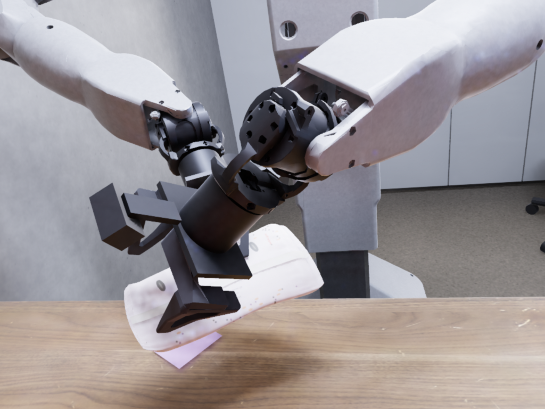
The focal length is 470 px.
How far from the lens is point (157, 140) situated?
2.259 feet

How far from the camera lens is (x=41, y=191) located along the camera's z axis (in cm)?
131.2

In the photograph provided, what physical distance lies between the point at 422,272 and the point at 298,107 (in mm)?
1939

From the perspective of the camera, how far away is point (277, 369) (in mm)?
579

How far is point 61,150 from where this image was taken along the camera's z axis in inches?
55.52

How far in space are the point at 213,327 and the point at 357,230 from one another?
1.993 feet

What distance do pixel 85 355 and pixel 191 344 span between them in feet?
0.49

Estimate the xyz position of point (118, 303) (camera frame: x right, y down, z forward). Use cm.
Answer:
(-24.5, 15.7, 74.4)

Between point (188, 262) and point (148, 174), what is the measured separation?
1.66 m

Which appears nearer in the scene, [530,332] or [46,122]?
[530,332]

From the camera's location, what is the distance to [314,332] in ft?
2.06

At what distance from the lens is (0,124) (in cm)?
117.9

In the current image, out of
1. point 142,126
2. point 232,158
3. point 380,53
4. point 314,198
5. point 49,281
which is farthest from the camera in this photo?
point 49,281

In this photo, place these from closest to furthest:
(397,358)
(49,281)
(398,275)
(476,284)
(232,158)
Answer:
1. (232,158)
2. (397,358)
3. (49,281)
4. (398,275)
5. (476,284)

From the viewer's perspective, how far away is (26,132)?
1267 millimetres

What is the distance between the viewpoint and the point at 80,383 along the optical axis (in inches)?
23.66

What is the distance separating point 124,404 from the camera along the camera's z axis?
0.56 m

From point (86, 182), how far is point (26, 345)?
923mm

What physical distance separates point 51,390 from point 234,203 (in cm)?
40.9

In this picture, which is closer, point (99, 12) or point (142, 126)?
point (142, 126)

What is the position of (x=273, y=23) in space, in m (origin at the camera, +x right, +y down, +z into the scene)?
(0.001, -0.310, 0.805)

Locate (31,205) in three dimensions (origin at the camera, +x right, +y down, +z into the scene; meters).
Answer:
(-0.654, 0.002, 1.271)

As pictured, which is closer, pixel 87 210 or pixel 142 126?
pixel 142 126
